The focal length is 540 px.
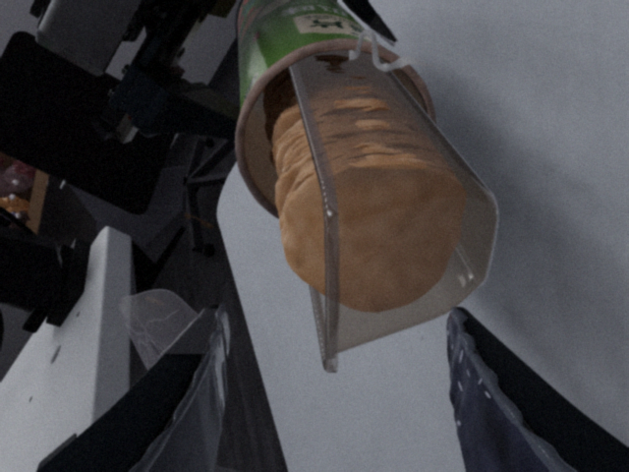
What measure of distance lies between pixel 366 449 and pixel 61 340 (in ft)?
1.197

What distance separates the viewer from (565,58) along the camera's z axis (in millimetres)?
258

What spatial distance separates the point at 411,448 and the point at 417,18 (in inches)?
11.65

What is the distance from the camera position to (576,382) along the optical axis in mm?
192

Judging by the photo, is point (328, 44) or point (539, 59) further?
point (539, 59)

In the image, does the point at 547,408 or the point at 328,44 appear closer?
the point at 547,408

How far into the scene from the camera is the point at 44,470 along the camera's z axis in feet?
0.189

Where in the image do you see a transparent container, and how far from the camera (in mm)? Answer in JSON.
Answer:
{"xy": [351, 155], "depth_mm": 127}

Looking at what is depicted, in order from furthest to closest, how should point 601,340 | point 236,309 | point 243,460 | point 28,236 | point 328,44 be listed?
point 236,309
point 243,460
point 28,236
point 601,340
point 328,44

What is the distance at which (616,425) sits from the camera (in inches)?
6.92

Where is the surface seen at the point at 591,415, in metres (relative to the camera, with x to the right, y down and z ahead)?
(0.094, 0.061, 0.183)

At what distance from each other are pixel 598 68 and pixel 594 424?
0.220 meters

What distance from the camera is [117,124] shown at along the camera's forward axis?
0.902ft

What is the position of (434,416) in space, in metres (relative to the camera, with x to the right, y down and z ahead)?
(0.053, 0.079, 0.236)

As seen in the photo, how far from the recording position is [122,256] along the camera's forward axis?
546 millimetres

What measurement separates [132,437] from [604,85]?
24.2cm

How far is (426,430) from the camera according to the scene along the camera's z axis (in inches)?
9.34

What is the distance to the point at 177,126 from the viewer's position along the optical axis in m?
0.256
